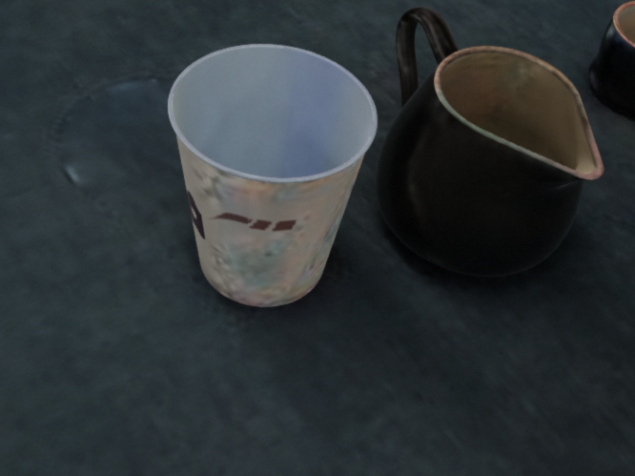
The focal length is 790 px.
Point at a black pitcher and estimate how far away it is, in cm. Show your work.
Pixel: (440, 187)
Opposite edges: (427, 259), (522, 51)
Apparent size = √((522 - 427)² + (259 - 51)²) = 229 px
Real size ≈ 9.6 cm
Depth = focal length · real size / apparent size = 790 · 9.6 / 229 = 33.1 cm
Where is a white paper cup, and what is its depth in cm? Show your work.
Pixel: (242, 134)
Opposite edges: (257, 43), (310, 290)
Apparent size = √((310 - 257)² + (290 - 43)²) = 253 px
Real size ≈ 9.8 cm
Depth = focal length · real size / apparent size = 790 · 9.8 / 253 = 30.6 cm
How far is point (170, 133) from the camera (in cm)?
37.4
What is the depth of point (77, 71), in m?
0.39
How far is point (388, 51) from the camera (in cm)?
44.0
